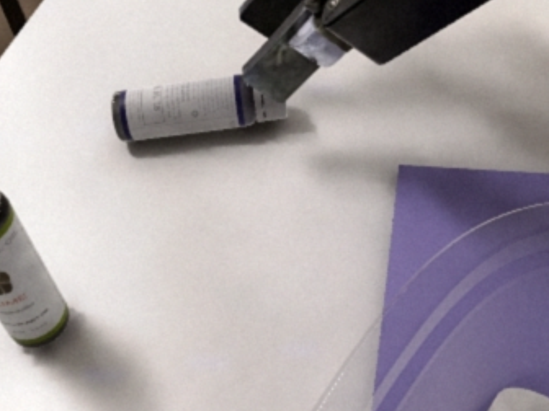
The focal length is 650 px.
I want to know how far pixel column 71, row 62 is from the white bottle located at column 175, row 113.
about 10.8 cm
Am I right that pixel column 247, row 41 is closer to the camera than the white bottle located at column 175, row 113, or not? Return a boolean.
false
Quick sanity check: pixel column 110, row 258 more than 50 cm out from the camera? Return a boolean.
false
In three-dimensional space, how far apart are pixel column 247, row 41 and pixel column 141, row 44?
about 6.1 cm
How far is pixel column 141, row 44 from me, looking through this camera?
about 36.0 cm
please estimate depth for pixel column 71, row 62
about 35.5 cm
